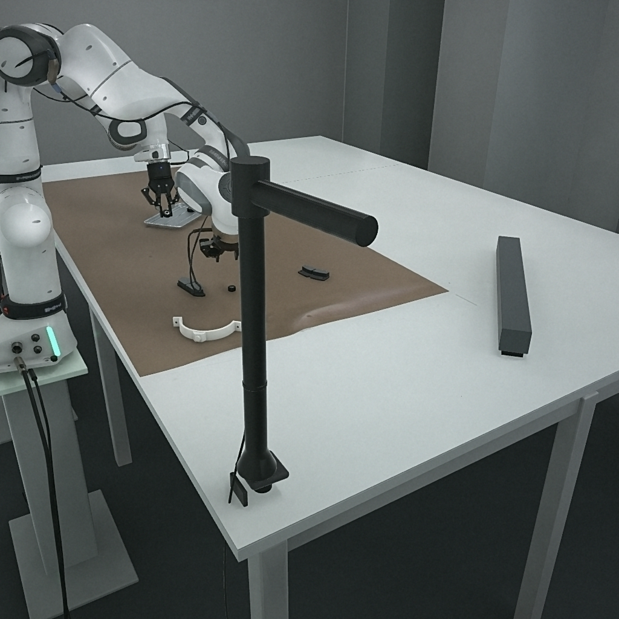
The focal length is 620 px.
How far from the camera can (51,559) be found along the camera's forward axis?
1.637 meters

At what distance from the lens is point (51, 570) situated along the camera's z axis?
1650mm

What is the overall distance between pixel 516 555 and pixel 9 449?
1.687m

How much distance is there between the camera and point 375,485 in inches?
37.89

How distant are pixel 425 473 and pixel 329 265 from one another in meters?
0.829

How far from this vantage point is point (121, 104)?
1.197 meters

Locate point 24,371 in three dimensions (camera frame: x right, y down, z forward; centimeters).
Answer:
(-61.0, 13.3, 132.2)

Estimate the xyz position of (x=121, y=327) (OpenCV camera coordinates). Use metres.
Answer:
(-0.429, 0.042, 1.410)

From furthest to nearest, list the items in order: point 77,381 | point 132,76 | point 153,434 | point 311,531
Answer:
1. point 77,381
2. point 153,434
3. point 132,76
4. point 311,531

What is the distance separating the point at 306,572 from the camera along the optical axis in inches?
66.77

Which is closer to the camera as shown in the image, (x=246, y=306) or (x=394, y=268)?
(x=246, y=306)

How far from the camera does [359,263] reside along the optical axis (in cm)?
175.9

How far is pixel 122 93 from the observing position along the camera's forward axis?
118.8cm

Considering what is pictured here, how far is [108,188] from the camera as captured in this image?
244.7 centimetres

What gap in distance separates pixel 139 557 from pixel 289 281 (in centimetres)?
88.1

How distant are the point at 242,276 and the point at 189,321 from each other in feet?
2.256

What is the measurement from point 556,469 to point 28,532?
1456 millimetres

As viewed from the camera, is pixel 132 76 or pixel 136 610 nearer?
pixel 132 76

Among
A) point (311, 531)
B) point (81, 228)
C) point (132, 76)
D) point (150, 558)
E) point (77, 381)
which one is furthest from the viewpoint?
point (77, 381)

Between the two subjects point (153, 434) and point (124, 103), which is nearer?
point (124, 103)

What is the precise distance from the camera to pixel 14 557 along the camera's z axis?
1.721m

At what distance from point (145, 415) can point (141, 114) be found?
1382mm

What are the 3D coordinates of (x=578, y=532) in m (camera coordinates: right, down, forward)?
(0.805, 0.667, 1.845)
